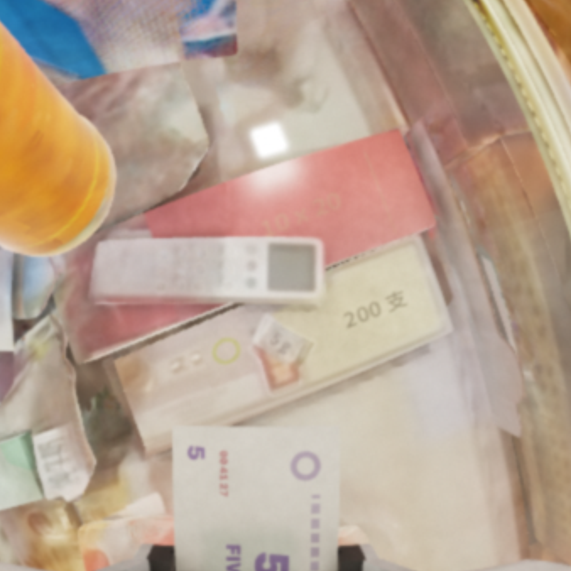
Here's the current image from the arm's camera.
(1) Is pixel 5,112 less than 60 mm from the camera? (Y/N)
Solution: N
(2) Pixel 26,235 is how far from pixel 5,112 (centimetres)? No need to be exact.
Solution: About 6 cm
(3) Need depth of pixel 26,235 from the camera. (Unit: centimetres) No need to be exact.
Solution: About 15 cm
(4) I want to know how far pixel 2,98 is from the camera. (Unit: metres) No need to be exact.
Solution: About 0.09 m
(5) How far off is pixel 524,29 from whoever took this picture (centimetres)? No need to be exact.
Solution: About 22 cm
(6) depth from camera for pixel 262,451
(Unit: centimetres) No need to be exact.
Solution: About 16 cm
